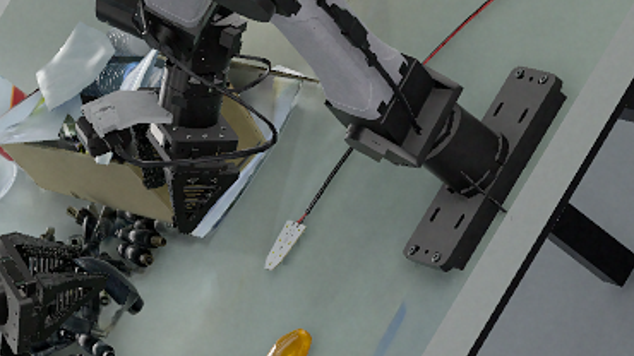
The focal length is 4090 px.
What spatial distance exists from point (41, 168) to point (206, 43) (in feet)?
1.593

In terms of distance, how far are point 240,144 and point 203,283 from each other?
13.9 centimetres

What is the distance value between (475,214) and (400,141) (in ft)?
0.307

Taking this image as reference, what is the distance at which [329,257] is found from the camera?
372.4 cm

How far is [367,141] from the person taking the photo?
3.529 meters

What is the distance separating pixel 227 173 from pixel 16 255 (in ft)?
0.672

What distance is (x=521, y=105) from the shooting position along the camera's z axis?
3.592 m

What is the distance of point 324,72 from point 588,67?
0.259 meters

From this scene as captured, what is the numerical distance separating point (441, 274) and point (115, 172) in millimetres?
444

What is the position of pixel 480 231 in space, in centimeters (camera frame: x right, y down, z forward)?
(14.2, 4.7, 356.2)

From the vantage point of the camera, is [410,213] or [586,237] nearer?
[410,213]

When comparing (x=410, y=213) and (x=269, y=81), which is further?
(x=269, y=81)

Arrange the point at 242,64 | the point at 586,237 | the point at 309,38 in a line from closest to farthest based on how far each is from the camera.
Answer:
1. the point at 309,38
2. the point at 242,64
3. the point at 586,237

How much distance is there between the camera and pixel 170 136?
363.9 cm

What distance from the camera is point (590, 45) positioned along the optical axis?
11.829 feet

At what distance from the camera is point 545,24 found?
12.056 ft

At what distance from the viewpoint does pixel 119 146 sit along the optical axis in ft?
11.924

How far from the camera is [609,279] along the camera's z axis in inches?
182.68

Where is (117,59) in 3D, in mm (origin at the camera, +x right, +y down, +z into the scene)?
(-198, -118, 4052)

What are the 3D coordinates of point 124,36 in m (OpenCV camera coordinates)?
(-0.188, -0.138, 3.999)

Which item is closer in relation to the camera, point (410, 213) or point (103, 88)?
point (410, 213)

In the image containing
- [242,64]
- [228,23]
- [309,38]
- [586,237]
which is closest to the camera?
[309,38]

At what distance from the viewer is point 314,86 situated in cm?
390.7
